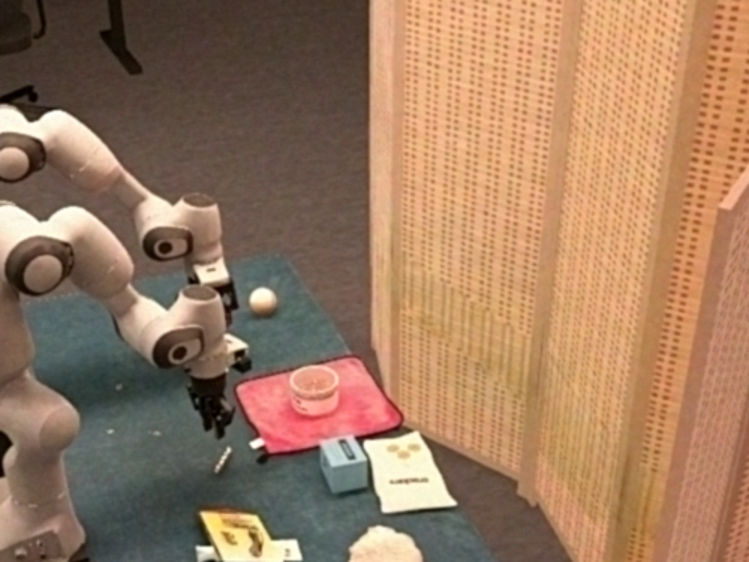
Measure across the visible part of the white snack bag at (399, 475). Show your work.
Actual size ≈ 13.4 cm
Opposite edges: (374, 482), (435, 466)
Size in pixels = √((435 - 374)² + (482 - 466)²) = 63 px
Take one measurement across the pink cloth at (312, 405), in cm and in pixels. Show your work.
Actual size ≈ 31.7 cm
Opposite edges: (248, 422), (381, 389)
Size in pixels = √((381 - 248)² + (422 - 389)²) = 137 px
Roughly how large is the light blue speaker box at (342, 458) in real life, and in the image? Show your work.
Actual size ≈ 11.1 cm
Opposite edges: (339, 437), (348, 489)
Size in pixels = √((348 - 339)² + (489 - 437)²) = 53 px
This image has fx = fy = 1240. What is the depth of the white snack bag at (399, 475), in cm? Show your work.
Depth = focal length × actual size / size in pixels = 1240 × 13.4 / 63 = 263.7 cm
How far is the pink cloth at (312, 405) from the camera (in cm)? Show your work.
Depth = focal length × actual size / size in pixels = 1240 × 31.7 / 137 = 286.9 cm
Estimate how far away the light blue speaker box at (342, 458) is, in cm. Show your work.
Depth = focal length × actual size / size in pixels = 1240 × 11.1 / 53 = 259.7 cm
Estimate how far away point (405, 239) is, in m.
3.51
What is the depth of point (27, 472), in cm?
228.9
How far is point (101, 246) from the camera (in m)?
2.13
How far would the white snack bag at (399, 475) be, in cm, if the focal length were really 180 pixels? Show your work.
Depth = focal length × actual size / size in pixels = 180 × 13.4 / 63 = 38.3 cm
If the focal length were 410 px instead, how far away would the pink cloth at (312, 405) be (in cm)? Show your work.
Depth = focal length × actual size / size in pixels = 410 × 31.7 / 137 = 94.9 cm
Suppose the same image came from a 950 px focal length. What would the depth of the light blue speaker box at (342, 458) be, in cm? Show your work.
Depth = focal length × actual size / size in pixels = 950 × 11.1 / 53 = 199.0 cm
